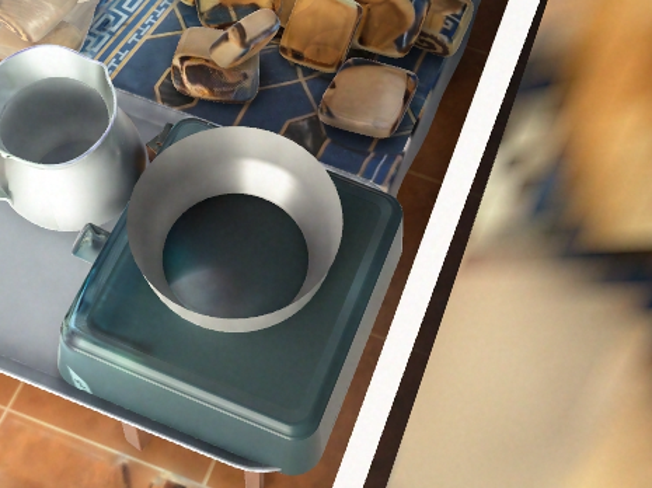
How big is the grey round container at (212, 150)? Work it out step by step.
Real size: about 21.1 cm
Opposite edges: (162, 299), (309, 152)
Size in the image = sqrt((309 - 162)^2 + (299 - 152)^2) = 208 px
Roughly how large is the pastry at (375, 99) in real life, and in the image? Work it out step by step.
Real size: about 11.2 cm
Opposite edges: (329, 84), (406, 110)
Size in the image = sqrt((406 - 329)^2 + (110 - 84)^2) = 81 px
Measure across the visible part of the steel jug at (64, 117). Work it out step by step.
Real size: about 19.5 cm
Opposite edges: (21, 214), (92, 58)
Size in the image = sqrt((92 - 21)^2 + (214 - 58)^2) = 171 px
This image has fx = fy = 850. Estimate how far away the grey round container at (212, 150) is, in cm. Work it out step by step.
Depth = focal length * real size / size in the image = 850 * 21.1 / 208 = 86.2 cm
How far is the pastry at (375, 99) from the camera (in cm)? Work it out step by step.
Depth = focal length * real size / size in the image = 850 * 11.2 / 81 = 117.5 cm
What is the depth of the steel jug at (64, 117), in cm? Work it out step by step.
Depth = focal length * real size / size in the image = 850 * 19.5 / 171 = 96.9 cm
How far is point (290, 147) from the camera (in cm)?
87.3
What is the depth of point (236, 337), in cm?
86.4
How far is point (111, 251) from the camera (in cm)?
88.8
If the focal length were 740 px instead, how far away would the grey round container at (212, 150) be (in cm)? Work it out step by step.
Depth = focal length * real size / size in the image = 740 * 21.1 / 208 = 75.1 cm
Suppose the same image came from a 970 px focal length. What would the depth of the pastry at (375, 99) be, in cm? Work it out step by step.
Depth = focal length * real size / size in the image = 970 * 11.2 / 81 = 134.1 cm
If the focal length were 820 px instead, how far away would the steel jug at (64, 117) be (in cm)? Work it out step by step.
Depth = focal length * real size / size in the image = 820 * 19.5 / 171 = 93.5 cm
